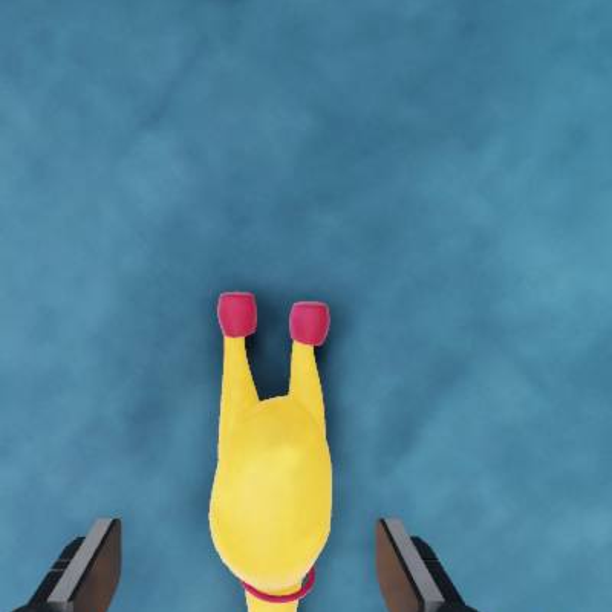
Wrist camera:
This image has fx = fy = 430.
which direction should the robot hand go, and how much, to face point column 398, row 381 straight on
0.059 m right and 0.047 m up
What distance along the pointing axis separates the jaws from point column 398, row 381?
0.021 m
